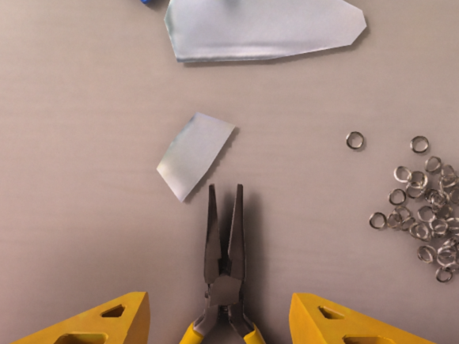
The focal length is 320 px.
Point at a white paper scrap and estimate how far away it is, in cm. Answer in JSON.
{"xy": [181, 177], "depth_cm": 13.8}
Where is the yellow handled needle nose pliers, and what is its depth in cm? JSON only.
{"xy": [229, 278], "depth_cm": 13.6}
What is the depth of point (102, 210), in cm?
14.3
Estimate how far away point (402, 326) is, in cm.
14.7
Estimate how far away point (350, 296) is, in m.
0.145
